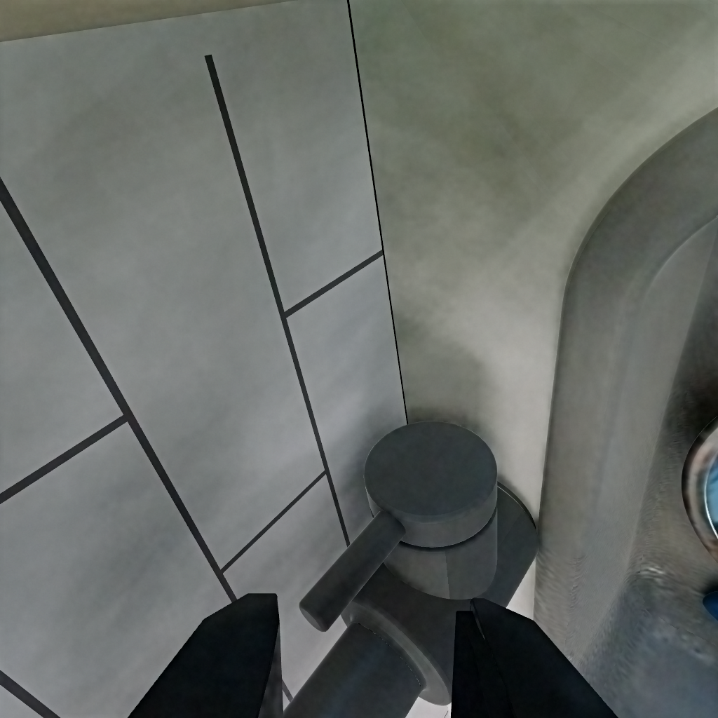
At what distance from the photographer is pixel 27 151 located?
2.56 inches

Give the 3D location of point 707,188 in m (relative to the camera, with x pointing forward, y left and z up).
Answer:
(0.072, -0.051, 0.025)

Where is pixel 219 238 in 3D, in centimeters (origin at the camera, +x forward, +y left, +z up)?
(9.0, 2.6, 2.2)

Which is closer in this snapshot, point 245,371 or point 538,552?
point 245,371

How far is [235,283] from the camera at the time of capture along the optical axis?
0.10 m

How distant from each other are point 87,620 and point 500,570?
0.319 feet

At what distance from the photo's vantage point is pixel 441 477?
0.369 feet

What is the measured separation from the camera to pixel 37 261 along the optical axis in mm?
69

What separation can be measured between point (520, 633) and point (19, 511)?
7.7cm

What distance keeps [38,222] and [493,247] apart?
0.08m

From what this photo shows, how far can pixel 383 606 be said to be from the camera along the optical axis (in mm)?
119

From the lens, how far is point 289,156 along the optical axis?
0.319ft

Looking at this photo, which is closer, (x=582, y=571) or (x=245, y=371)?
(x=245, y=371)

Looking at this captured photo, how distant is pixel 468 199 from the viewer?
0.10 metres

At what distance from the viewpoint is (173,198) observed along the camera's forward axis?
0.08m

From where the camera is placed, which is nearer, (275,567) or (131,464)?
(131,464)
